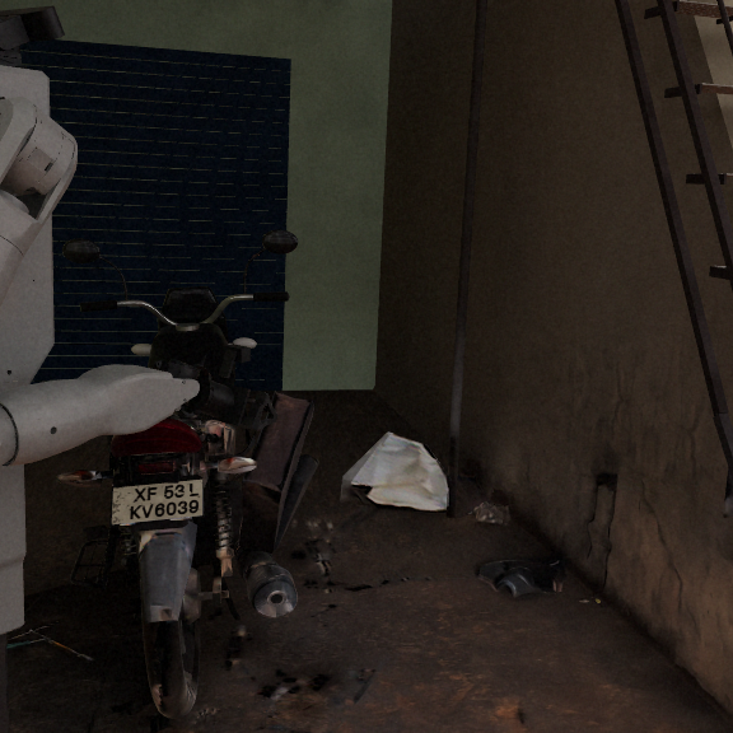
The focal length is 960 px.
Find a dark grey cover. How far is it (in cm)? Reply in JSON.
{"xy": [499, 572], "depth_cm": 349.1}
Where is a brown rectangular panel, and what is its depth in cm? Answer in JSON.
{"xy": [262, 485], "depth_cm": 240.8}
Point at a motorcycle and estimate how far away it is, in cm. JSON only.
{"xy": [192, 513], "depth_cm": 220.2}
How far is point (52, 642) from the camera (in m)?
2.88
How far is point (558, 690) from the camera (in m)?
2.78
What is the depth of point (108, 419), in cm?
139.6
